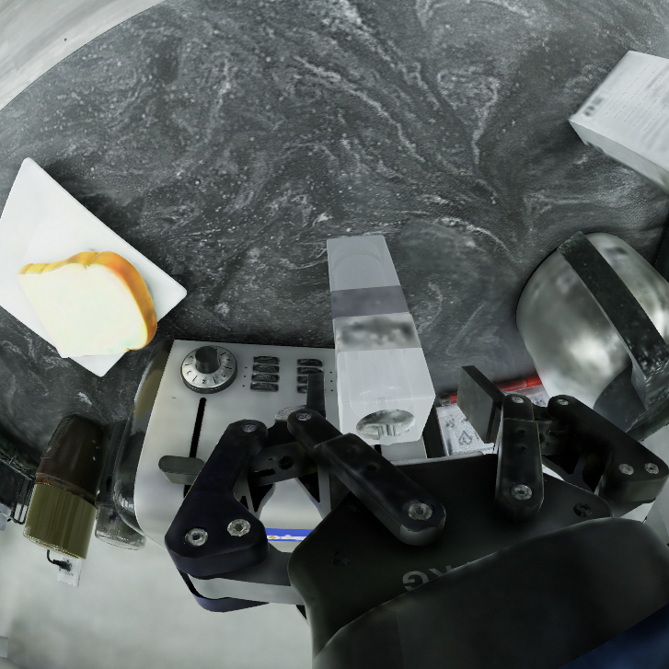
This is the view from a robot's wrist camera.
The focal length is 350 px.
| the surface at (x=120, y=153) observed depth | 20 cm |
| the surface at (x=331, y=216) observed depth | 25 cm |
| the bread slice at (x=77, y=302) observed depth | 25 cm |
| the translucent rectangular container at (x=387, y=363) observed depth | 17 cm |
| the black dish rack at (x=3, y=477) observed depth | 43 cm |
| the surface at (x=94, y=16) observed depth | 56 cm |
